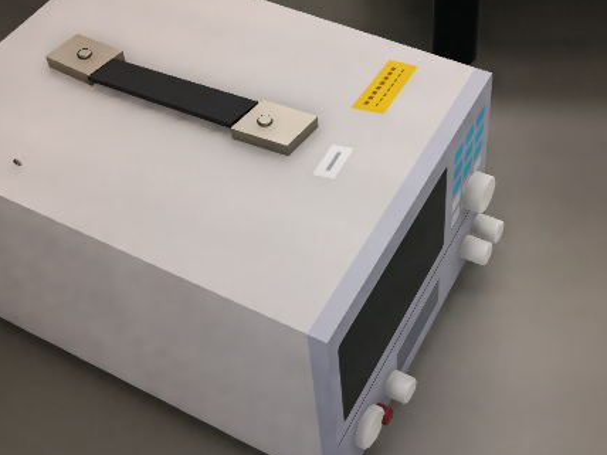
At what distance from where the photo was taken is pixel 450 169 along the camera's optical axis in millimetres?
602

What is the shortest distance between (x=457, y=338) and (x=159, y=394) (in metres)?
0.215

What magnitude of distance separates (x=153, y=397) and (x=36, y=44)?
0.851ft

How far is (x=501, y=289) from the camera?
0.724 m

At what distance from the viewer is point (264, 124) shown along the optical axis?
1.933ft

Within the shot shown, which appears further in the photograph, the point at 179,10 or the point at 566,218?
the point at 566,218

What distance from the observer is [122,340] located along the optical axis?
635 millimetres

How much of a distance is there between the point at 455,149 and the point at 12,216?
0.900 feet

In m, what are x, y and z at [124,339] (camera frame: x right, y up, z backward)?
(-0.115, -0.072, -0.632)

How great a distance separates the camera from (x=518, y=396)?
66.2 centimetres

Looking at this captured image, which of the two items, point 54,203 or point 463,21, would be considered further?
point 463,21

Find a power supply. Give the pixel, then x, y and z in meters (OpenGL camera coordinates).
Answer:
(163, 179), at (-0.083, 0.029, -0.580)

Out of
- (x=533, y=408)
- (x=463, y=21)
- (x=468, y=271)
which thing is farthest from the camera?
(x=463, y=21)

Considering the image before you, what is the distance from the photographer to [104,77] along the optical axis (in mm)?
637

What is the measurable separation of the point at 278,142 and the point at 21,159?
0.159m

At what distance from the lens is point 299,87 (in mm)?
629

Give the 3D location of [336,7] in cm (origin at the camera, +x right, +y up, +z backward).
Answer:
(3.4, 22.5, -98.1)

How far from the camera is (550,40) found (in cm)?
92.1
